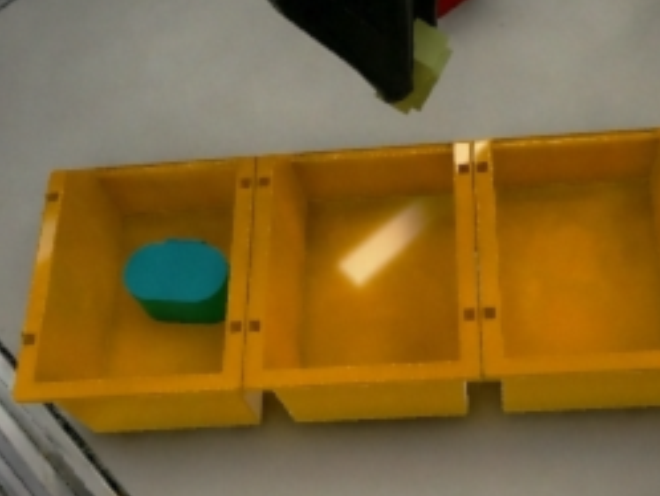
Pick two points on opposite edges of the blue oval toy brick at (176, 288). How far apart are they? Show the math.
Actual size: about 5.1 cm
Edge pixels: (176, 238), (176, 322)
Size in the image = 322 - 238 = 84 px
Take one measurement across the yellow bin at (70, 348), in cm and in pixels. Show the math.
Actual size: about 16.3 cm
Edge pixels: (132, 164), (138, 429)
Size in the image = sqrt((138 - 132)^2 + (429 - 164)^2) = 265 px
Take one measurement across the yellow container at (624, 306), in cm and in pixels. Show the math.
Actual size: about 16.3 cm
Edge pixels: (590, 132), (608, 408)
Size in the image = sqrt((608 - 590)^2 + (408 - 132)^2) = 277 px
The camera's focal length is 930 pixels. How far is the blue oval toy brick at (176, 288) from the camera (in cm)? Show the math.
Depth = focal length * actual size / size in the image = 930 * 5.1 / 84 = 56.5 cm
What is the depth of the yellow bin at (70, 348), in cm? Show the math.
Depth = focal length * actual size / size in the image = 930 * 16.3 / 265 = 57.2 cm
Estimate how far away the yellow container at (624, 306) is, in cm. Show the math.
Depth = focal length * actual size / size in the image = 930 * 16.3 / 277 = 54.7 cm
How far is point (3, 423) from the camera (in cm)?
58.2
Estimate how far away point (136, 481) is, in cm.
53.9
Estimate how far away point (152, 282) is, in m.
0.553
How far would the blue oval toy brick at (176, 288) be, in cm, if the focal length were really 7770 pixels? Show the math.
Depth = focal length * actual size / size in the image = 7770 * 5.1 / 84 = 471.8 cm
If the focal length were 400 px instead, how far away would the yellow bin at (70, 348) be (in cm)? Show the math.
Depth = focal length * actual size / size in the image = 400 * 16.3 / 265 = 24.6 cm
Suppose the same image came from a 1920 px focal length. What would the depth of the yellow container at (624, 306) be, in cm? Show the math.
Depth = focal length * actual size / size in the image = 1920 * 16.3 / 277 = 113.0 cm
